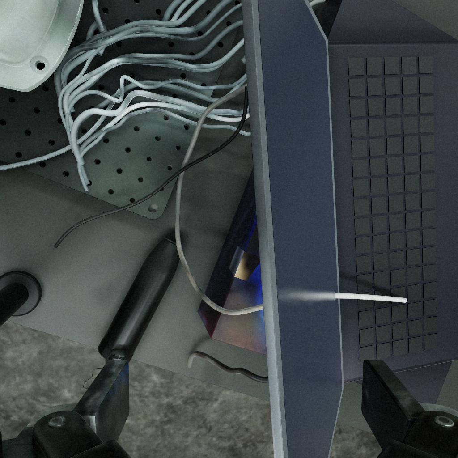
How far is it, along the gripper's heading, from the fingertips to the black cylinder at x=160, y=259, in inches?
About 11.8 in along the axis.

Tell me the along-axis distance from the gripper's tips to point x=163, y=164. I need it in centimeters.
32.3 cm along the approach axis.

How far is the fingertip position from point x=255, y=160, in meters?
0.087 m away.

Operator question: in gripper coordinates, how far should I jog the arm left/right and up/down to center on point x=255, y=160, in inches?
Shift 0.2 in to the right and 3.3 in up.

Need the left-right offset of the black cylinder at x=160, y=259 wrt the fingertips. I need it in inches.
Should be 3.3 in to the left.

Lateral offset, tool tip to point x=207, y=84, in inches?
It comes to 1.2 in to the left.

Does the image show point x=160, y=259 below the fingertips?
No.

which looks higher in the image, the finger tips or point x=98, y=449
In the image, the finger tips appear higher than point x=98, y=449.

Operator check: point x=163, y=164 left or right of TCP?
Left, I think.

